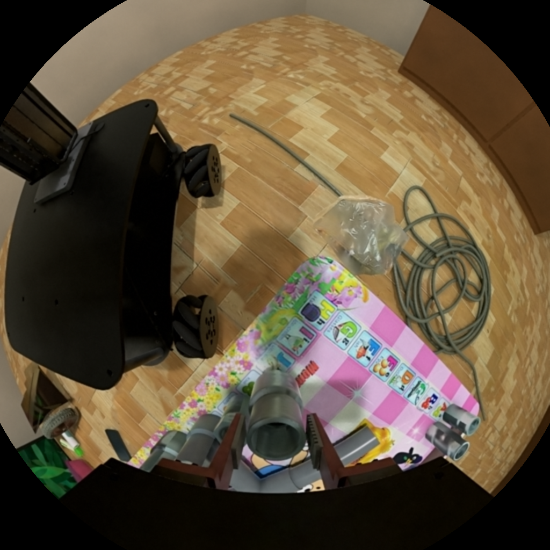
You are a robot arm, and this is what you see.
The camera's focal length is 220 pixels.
<question>what move, relative to the hand itself, reaches the gray pipe seen at (364, 440)</question>
<answer>10.5 cm right; 8.1 cm down; 6.9 cm forward</answer>
<question>Does the end effector have to travel left to line up with the clear plastic bag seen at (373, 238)? Return a boolean.</question>
<answer>False</answer>
<question>how far forward along the gripper's axis is the clear plastic bag relative to the finger tips</question>
<answer>About 25.8 cm</answer>
<question>Say whether I should move up or down, in my camera's view, to point at the clear plastic bag.</question>
<answer>Up</answer>
